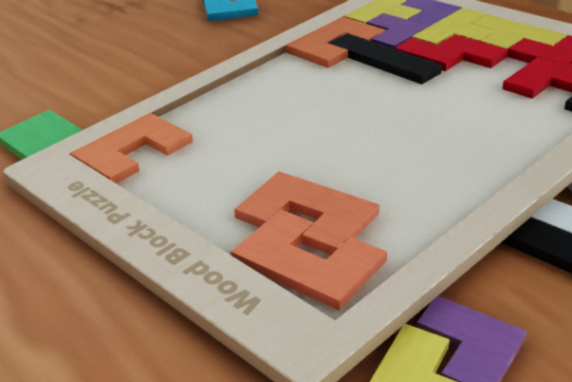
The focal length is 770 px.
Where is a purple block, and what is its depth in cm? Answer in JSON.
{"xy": [479, 347], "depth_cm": 23.4}
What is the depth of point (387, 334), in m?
0.238
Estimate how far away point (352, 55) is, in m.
0.386
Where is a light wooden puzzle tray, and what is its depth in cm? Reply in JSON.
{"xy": [257, 121], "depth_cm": 34.8}
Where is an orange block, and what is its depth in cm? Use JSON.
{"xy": [266, 254], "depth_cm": 26.6}
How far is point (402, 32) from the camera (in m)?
0.397
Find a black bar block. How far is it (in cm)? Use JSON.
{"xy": [429, 70], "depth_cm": 36.1}
